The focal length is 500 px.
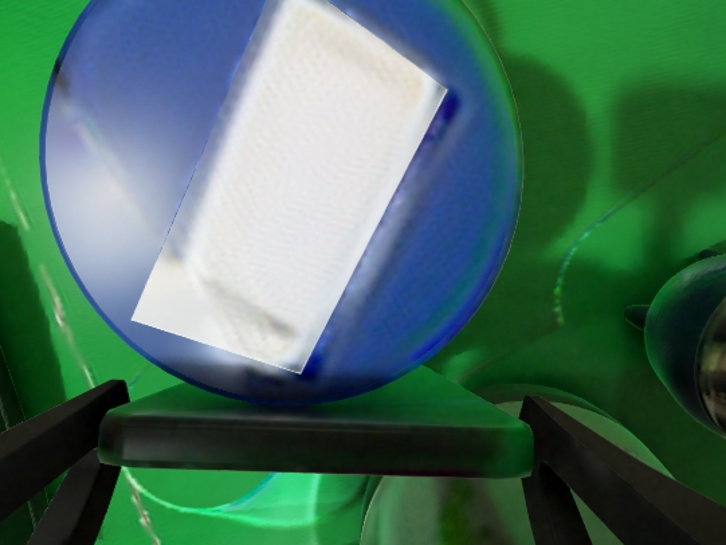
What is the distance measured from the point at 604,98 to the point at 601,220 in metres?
0.056

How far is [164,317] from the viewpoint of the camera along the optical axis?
0.307 ft

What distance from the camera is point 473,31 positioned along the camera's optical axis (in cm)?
8.8

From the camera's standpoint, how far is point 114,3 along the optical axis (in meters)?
0.086

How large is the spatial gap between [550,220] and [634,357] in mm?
85

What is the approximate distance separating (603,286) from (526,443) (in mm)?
185

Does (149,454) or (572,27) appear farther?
(572,27)

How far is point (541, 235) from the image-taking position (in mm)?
241

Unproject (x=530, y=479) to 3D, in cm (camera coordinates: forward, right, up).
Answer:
(10.6, 3.6, -4.5)

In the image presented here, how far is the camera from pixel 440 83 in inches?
3.46

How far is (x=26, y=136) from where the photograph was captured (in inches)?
9.00

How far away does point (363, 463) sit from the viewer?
0.084 metres

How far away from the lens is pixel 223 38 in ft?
0.285

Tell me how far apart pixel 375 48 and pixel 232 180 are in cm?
3.4

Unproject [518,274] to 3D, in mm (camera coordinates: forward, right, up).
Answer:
(244, 77, -1)

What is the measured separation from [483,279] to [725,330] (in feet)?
0.459

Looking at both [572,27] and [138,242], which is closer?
[138,242]

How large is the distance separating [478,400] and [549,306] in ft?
0.478

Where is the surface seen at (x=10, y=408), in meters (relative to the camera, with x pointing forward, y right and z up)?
(0.240, -0.171, -0.066)

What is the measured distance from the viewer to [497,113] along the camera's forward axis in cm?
9.0

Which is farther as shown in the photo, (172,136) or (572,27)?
(572,27)
